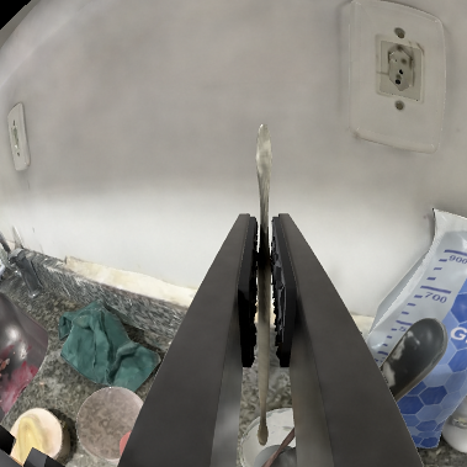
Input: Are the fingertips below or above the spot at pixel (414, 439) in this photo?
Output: above
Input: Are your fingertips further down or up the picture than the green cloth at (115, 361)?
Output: up
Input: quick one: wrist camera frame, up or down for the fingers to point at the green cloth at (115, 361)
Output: down
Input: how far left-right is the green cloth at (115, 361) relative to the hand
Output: 19.4 cm to the left
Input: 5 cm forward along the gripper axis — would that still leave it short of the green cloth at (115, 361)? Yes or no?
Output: yes
